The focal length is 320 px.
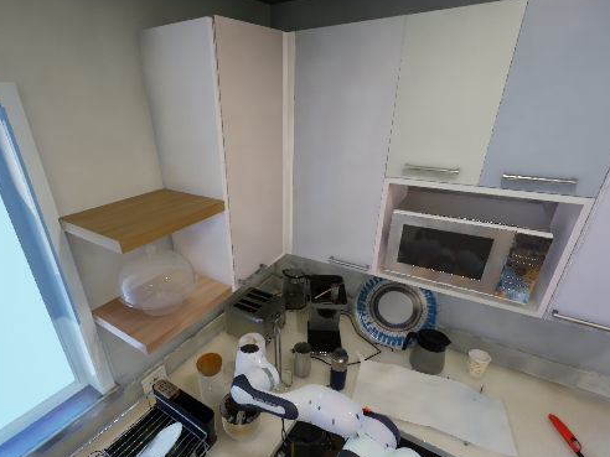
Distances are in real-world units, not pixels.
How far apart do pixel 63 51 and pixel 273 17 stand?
1080 millimetres

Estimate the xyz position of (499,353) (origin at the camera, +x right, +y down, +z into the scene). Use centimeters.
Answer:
(91.2, 62.6, 165.9)

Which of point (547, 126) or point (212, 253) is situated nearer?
point (547, 126)

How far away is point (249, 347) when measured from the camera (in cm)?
109.9

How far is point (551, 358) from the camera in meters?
1.582

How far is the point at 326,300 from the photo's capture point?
59.66 inches

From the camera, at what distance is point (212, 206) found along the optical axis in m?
1.074

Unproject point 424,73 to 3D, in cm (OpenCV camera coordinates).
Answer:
(35.4, -47.1, 114.7)

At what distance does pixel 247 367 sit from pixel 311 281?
67.1 centimetres

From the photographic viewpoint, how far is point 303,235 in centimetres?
154.6

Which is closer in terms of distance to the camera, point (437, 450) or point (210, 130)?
point (210, 130)

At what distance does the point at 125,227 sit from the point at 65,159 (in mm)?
307

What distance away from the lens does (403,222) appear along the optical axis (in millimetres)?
1325

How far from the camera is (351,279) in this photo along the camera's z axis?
76.44 inches

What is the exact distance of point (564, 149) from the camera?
3.458 feet

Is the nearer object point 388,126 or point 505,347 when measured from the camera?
point 388,126

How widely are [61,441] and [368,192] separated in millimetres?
1474
